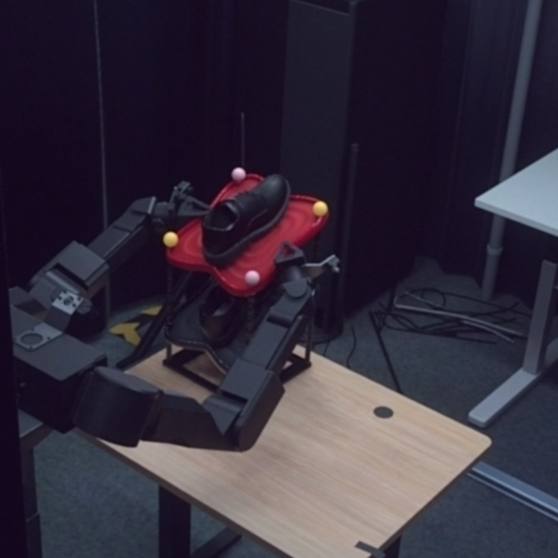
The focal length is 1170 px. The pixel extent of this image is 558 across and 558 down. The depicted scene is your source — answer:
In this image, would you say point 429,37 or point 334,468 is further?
point 429,37

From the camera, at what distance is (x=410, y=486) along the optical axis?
2.484m

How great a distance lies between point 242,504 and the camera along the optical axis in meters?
2.407

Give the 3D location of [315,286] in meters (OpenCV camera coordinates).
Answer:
(0.085, 0.017, 2.732)

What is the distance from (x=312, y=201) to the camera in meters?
2.679

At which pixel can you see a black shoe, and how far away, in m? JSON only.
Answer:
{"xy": [238, 220], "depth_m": 2.557}

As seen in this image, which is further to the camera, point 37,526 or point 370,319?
point 370,319

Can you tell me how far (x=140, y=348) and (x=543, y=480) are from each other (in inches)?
55.24

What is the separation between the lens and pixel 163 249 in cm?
426.8

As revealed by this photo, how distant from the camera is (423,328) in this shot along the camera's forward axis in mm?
4323

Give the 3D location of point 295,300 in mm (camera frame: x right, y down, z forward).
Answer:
(36, 44, 2446)

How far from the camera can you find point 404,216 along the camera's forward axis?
4.411 metres

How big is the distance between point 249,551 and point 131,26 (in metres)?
1.697

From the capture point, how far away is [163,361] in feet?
9.264

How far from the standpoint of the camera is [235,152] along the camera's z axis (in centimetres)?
413.4

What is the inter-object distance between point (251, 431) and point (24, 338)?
49.6 cm

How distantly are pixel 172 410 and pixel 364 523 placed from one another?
521 millimetres

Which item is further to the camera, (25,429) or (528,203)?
(528,203)
